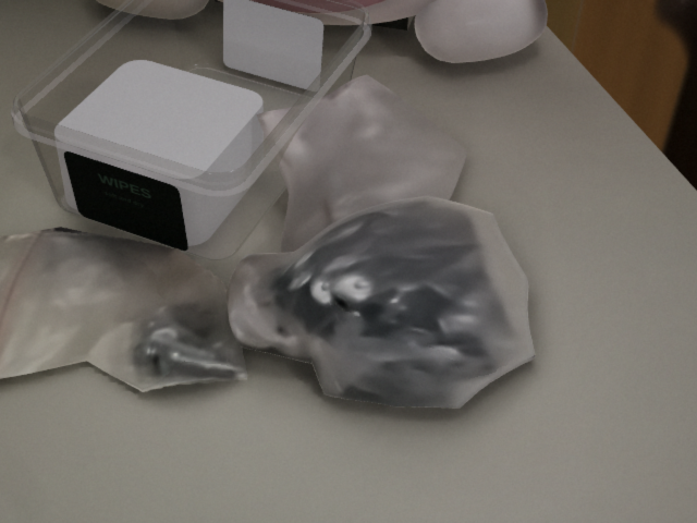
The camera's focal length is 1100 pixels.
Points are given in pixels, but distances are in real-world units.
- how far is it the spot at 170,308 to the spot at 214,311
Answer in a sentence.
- The distance from the spot at 170,308 to the spot at 214,311 is 1.9 centimetres.
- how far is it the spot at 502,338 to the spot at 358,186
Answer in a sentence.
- The distance from the spot at 502,338 to the spot at 358,186 is 10.4 centimetres.
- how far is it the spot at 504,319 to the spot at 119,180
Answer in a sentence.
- The distance from the spot at 504,319 to the spot at 119,180 is 18.0 centimetres.
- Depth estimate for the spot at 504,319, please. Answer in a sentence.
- The scene depth at the spot at 504,319 is 46.8 centimetres.
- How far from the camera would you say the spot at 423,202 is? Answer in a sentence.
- The camera sees the spot at 423,202 at a depth of 51.3 centimetres.
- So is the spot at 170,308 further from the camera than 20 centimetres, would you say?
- Yes
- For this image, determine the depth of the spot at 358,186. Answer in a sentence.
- The camera is separated from the spot at 358,186 by 51.4 centimetres.
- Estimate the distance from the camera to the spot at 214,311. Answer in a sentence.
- The spot at 214,311 is at a depth of 48.0 centimetres.
